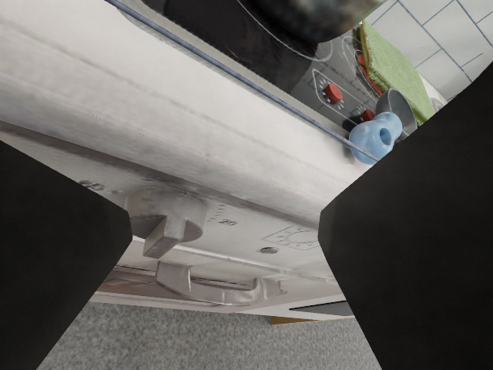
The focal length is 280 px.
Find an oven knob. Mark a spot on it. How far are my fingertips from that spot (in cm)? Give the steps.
Where the fingertips would meet: pixel (225, 224), depth ≈ 10.0 cm
Oven knob: pixel (156, 224), depth ≈ 13.3 cm
Ahead = object depth - fingertip depth = 13.3 - 10.0 = 3.3 cm
Right of the fingertips ≈ -3.5 cm
Down from the fingertips ≈ 0.5 cm
Distance = √(ahead² + right² + down²) = √(3.3² + (-3.5)² + 0.5²) = 4.8 cm
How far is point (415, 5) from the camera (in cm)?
31.5
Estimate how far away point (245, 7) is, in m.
0.154
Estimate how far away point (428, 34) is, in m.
0.343
